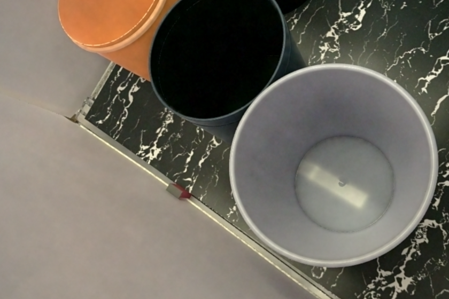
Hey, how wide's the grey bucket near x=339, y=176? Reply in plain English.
245 mm, roughly.
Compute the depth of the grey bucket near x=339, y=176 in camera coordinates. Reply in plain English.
It's roughly 642 mm from the lens.
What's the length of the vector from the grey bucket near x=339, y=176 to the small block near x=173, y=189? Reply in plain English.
Approximately 362 mm.
